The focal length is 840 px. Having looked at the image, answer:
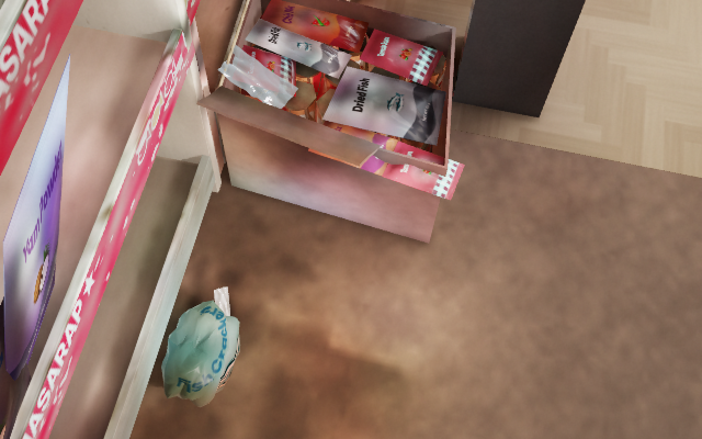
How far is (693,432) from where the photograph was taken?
43.96 inches

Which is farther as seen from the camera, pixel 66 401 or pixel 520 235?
pixel 520 235

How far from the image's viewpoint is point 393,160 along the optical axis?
1069mm

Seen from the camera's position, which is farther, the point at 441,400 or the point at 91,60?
the point at 441,400

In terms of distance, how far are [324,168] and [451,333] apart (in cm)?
28.8

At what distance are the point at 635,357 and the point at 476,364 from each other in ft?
0.726

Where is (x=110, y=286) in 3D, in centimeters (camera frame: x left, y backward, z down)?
(31.5, -110.5, 8.8)

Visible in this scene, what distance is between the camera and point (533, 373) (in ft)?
3.766

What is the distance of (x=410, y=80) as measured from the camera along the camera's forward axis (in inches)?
45.73

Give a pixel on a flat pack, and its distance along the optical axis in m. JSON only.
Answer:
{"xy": [415, 113], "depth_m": 1.105}

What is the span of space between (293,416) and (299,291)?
0.584 ft

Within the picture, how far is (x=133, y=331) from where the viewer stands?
3.533 ft

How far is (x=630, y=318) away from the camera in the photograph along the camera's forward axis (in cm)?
118.9

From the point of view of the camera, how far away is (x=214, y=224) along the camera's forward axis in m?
1.239

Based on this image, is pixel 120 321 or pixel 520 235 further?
pixel 520 235

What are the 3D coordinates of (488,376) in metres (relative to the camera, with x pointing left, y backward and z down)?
(-0.186, -1.144, 0.213)

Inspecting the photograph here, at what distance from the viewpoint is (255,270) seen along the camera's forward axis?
3.959 ft

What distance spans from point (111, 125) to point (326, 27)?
0.385 m
